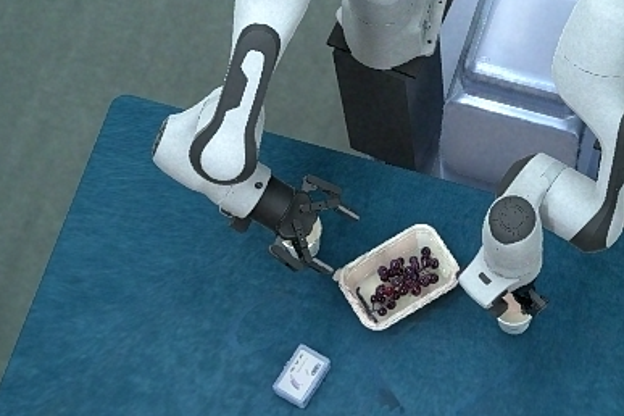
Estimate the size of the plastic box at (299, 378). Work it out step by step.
True size ≈ 9.2 cm
Edge pixels: (286, 399), (317, 352)
Size in the image = √((317 − 286)² + (399 − 352)²) = 56 px
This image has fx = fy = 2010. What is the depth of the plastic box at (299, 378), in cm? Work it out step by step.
Depth = focal length × true size / size in the image = 2010 × 9.2 / 56 = 330.2 cm
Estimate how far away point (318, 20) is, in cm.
437.8
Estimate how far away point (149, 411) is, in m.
3.280
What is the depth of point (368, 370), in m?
3.283
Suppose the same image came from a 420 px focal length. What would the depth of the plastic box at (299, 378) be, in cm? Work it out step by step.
Depth = focal length × true size / size in the image = 420 × 9.2 / 56 = 69.0 cm
